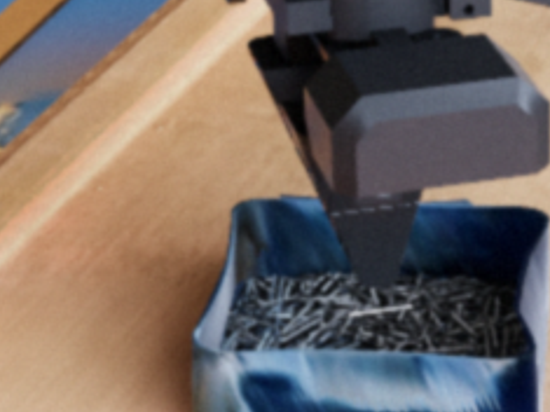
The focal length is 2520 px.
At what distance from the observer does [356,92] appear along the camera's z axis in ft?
2.244

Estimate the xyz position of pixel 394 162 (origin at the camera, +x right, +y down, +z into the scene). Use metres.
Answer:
(0.032, -0.012, 0.684)

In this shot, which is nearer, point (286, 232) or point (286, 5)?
point (286, 5)

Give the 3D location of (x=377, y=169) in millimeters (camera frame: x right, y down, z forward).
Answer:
(28, -10, 684)

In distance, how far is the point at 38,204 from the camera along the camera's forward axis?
915mm

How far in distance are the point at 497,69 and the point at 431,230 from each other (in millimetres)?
152

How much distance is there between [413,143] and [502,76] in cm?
3.1

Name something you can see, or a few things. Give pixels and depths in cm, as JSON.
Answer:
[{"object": "blue nail tray", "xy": [471, 246], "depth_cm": 83.9}]

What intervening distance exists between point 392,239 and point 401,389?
57mm

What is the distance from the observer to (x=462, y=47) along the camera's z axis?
708 millimetres

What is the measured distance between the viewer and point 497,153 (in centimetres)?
68.9

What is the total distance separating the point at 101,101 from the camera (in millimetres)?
998

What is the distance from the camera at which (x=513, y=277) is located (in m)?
0.842

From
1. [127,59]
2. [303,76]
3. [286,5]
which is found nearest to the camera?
[286,5]

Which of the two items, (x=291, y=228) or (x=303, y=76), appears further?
(x=291, y=228)

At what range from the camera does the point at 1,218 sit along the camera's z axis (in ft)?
2.971

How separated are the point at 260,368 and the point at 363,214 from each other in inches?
2.40

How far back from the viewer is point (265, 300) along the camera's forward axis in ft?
2.742
